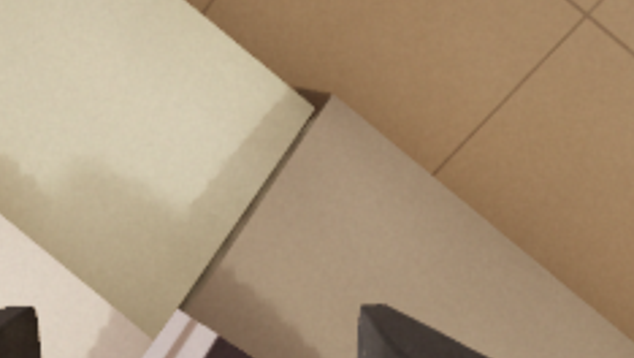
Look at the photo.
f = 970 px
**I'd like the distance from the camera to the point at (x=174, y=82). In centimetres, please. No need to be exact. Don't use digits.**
eighty-eight centimetres

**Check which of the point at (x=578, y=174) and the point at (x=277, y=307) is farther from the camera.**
the point at (x=578, y=174)

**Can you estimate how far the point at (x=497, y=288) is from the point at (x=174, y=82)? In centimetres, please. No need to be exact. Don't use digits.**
thirty-six centimetres

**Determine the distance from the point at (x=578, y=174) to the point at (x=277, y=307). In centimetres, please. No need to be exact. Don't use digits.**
forty-six centimetres

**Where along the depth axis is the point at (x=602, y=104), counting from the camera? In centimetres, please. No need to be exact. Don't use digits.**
ninety-eight centimetres

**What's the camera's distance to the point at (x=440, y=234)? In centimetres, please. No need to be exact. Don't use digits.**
ninety-five centimetres

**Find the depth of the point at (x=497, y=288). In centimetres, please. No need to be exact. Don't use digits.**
ninety-four centimetres

